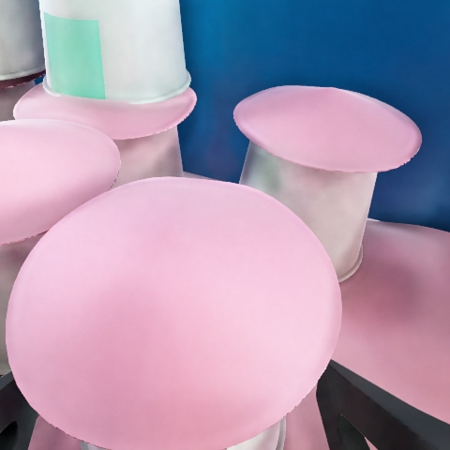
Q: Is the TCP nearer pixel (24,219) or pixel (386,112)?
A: Pixel (24,219).
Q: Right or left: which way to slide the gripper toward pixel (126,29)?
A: Left.
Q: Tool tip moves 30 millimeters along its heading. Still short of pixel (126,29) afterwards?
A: Yes.
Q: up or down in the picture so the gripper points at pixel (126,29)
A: Up.
